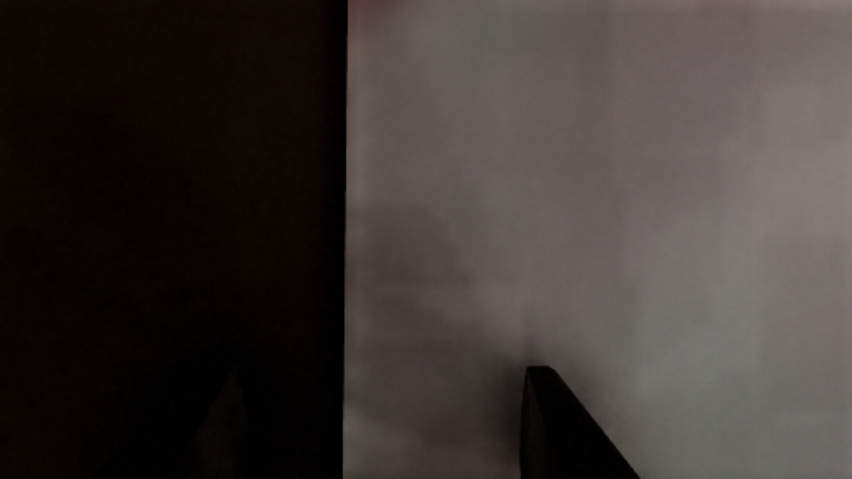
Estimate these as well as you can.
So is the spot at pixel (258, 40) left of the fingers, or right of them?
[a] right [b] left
[b] left

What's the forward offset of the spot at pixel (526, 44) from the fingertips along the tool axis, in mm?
20 millimetres

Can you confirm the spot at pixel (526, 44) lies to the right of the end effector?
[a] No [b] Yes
[b] Yes

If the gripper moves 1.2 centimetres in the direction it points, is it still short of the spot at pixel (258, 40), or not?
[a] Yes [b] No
[a] Yes

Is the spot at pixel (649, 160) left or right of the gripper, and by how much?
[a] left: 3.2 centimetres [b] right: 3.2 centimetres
[b] right: 3.2 centimetres

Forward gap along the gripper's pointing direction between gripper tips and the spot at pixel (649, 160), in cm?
1.4 centimetres

